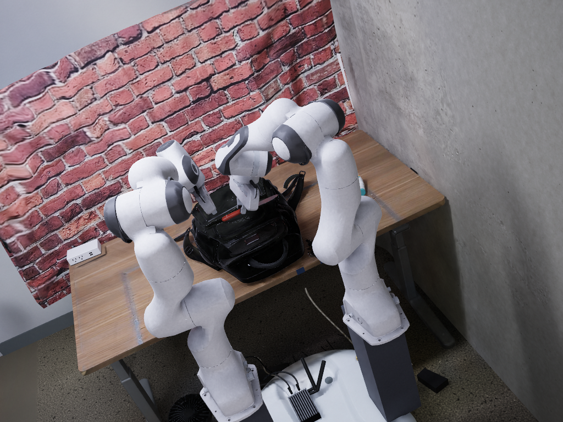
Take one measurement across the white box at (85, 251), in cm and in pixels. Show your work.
True span: about 15.5 cm
Opposite edges: (66, 259), (101, 245)
Span in the image = sqrt((101 - 66)^2 + (259 - 245)^2) = 38 px
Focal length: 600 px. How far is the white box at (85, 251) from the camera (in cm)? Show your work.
Depth = focal length * true span / span in the image = 600 * 15.5 / 38 = 244.7 cm
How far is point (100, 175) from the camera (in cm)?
253.6
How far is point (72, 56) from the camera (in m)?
2.266
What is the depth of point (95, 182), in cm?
254.1
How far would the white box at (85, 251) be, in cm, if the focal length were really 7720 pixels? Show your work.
Depth = focal length * true span / span in the image = 7720 * 15.5 / 38 = 3148.9 cm
